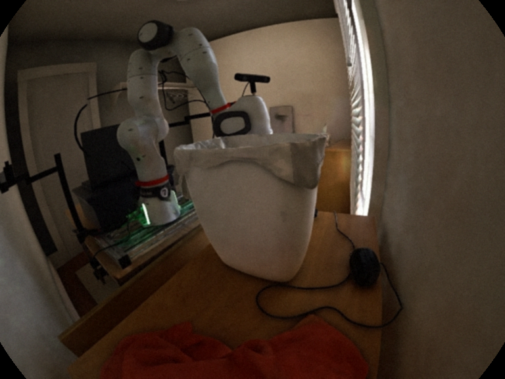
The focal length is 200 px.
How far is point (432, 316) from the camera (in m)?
0.155
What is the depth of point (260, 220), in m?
0.325
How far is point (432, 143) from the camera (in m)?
0.233
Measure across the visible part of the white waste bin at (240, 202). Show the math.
Actual size ≈ 24.7 cm
Opposite edges: (191, 197), (310, 237)
Size in pixels = √((310 − 191)² + (237 − 197)²) = 126 px
